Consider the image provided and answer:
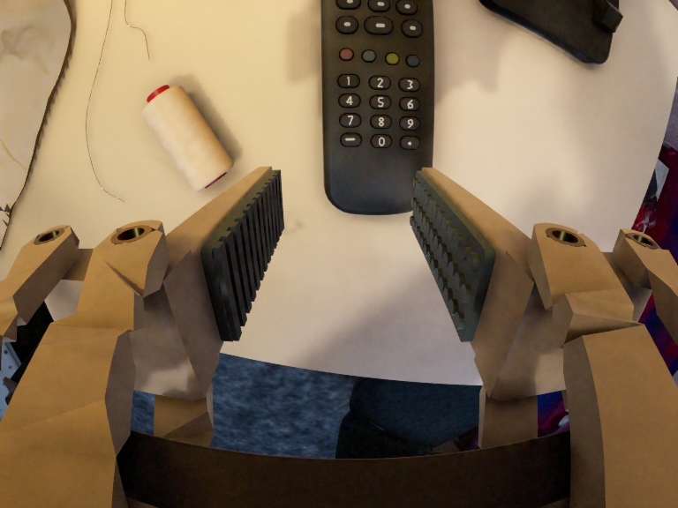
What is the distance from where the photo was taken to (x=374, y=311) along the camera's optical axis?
21.5cm

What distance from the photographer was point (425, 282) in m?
0.206

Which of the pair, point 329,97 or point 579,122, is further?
point 579,122

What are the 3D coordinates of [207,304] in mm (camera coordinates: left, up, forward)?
(21, -8, 50)

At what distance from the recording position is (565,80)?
0.473ft

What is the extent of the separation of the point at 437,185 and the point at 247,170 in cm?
12.1

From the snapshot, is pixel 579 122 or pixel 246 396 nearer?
pixel 579 122

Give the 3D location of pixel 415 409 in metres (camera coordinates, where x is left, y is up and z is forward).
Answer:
(-0.193, -0.394, 0.751)

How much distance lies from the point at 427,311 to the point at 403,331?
23 mm

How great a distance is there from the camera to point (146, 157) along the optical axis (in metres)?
0.163

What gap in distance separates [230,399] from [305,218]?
57.25 inches

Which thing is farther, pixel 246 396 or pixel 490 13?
pixel 246 396

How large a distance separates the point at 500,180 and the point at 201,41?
185mm

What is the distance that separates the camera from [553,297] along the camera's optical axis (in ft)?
0.093

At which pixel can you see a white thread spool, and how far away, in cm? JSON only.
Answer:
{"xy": [179, 143], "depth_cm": 13.8}

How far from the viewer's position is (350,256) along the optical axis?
196 millimetres

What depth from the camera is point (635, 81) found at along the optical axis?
5.41 inches

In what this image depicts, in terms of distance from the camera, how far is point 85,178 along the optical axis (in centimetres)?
16.6
